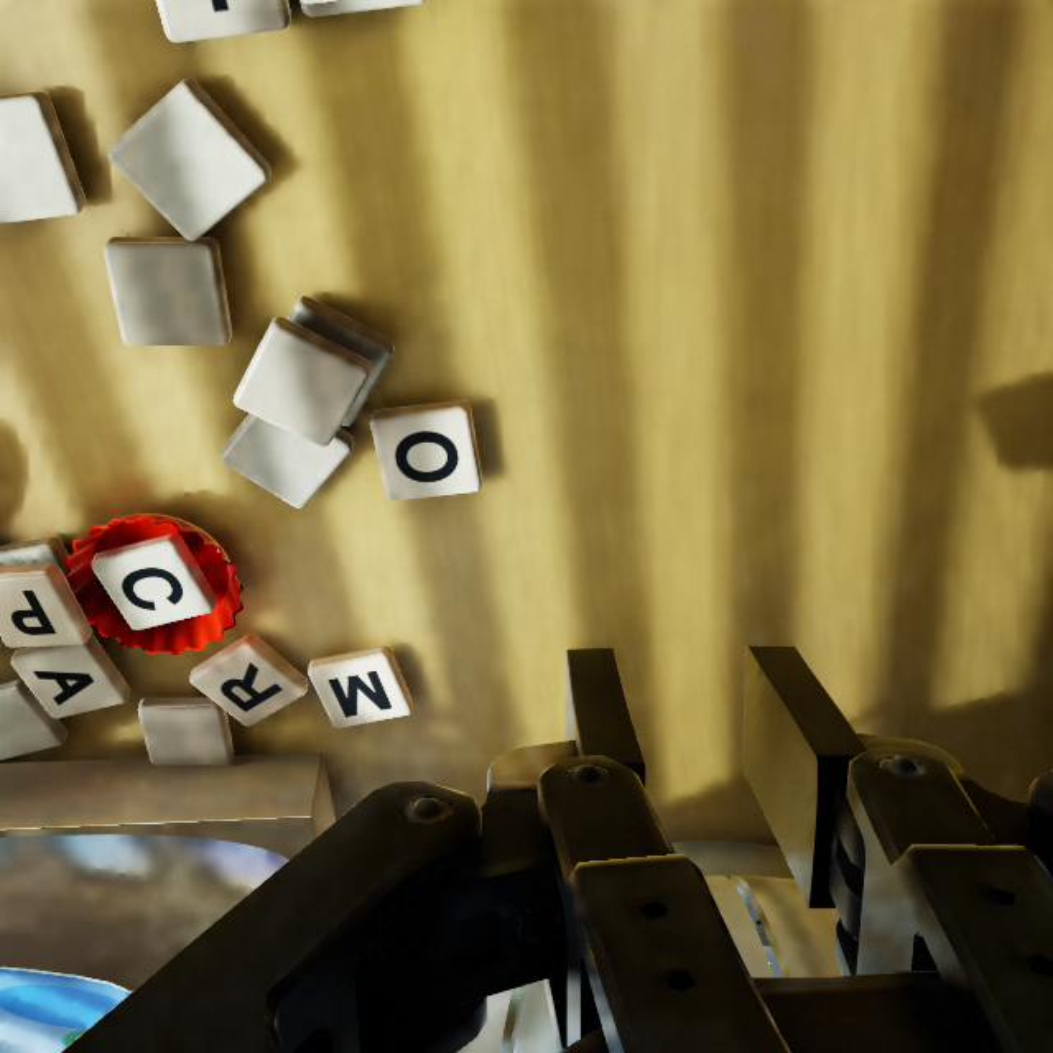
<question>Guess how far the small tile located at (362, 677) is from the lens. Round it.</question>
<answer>24 cm.</answer>
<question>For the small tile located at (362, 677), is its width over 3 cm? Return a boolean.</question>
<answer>False</answer>
